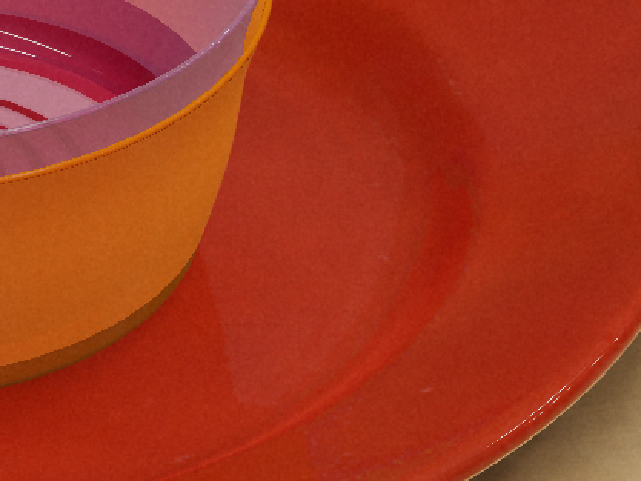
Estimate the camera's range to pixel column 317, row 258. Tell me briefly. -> Estimated at 67 centimetres.
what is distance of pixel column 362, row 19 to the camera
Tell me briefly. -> About 72 centimetres from the camera.
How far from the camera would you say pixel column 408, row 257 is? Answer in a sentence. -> The depth is 67 centimetres.
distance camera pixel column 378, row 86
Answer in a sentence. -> Its depth is about 71 centimetres.
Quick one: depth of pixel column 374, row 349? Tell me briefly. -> 65 centimetres.
